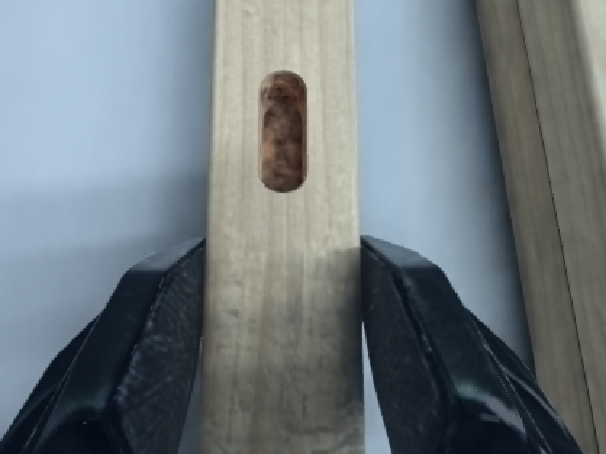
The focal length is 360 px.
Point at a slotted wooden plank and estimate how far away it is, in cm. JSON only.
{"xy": [302, 228], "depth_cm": 8.0}
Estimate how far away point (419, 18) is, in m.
0.132
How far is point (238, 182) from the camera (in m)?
0.082
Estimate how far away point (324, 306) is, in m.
0.077
